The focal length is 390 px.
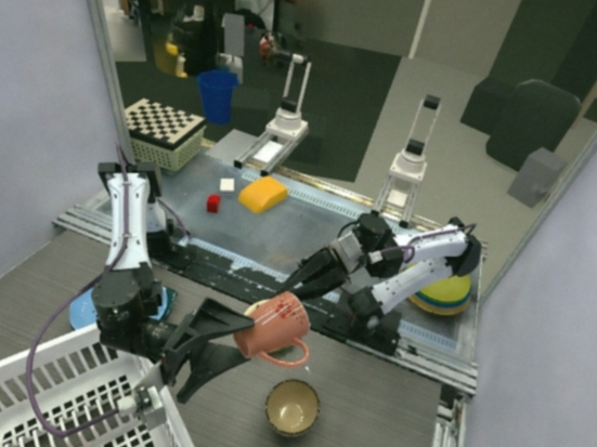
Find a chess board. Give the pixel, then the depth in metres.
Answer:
(159, 122), 1.409 metres

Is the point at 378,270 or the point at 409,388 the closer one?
the point at 378,270

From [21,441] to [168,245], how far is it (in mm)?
522

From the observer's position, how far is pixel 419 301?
43.21 inches

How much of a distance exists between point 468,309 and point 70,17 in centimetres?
130.2

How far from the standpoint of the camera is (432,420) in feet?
2.857

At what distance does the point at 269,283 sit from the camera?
3.638 feet

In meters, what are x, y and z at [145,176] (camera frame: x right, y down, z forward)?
(-0.269, -0.083, 0.740)

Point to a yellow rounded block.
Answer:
(260, 194)

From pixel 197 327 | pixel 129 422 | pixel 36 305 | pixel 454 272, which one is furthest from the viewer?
pixel 36 305

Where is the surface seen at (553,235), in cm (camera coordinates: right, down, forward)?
(56.5, 2.7, 81.3)

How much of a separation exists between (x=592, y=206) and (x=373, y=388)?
613 millimetres

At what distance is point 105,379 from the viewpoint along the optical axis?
2.877 ft

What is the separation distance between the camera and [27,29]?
3.148ft

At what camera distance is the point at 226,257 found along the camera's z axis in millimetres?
1166

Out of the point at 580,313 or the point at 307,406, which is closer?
the point at 580,313

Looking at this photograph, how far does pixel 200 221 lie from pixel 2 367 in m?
0.614

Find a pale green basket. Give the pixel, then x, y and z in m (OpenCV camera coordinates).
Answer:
(170,158), at (-0.420, -0.217, 1.377)

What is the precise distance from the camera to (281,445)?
32.04 inches

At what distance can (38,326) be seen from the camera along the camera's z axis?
965mm
